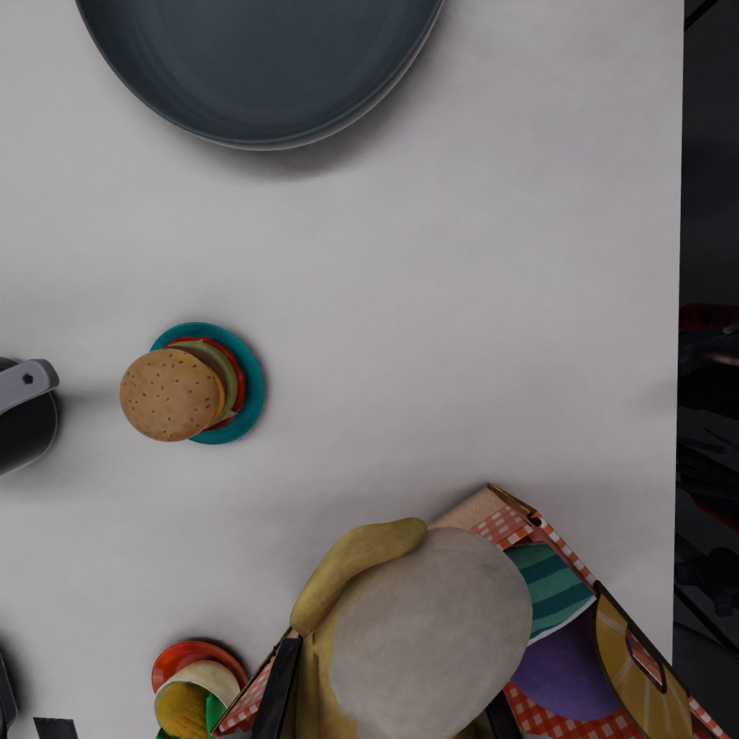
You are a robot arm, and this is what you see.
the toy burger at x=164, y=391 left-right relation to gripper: Left.
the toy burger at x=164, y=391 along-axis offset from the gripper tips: 114 millimeters.
